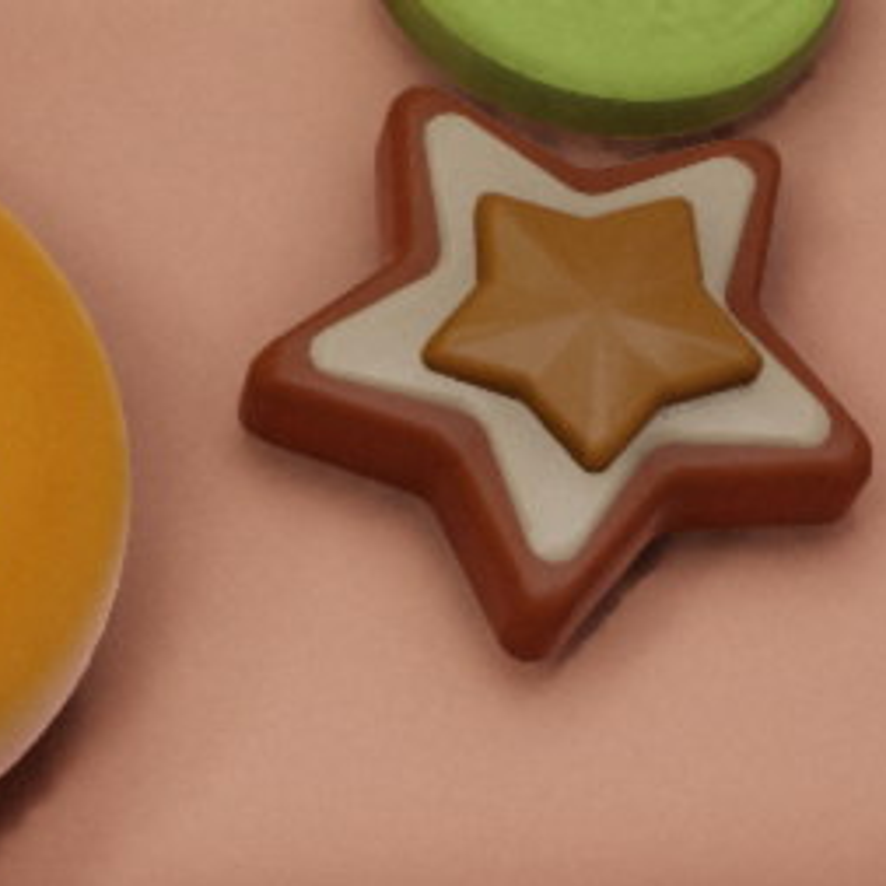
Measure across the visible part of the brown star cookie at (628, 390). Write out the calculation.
Actual span ≈ 4.7 cm
Endpoints: (375, 173), (790, 528)
Span in the image = sqrt((790 - 375)^2 + (528 - 173)^2) = 546 px
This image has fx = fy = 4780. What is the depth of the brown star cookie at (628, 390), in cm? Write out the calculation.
Depth = focal length * actual span / span in the image = 4780 * 4.7 / 546 = 41.1 cm
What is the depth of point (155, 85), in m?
0.422
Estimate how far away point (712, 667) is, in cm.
40.6
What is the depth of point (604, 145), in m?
0.428
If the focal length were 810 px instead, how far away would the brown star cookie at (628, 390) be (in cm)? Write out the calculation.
Depth = focal length * actual span / span in the image = 810 * 4.7 / 546 = 7.0 cm
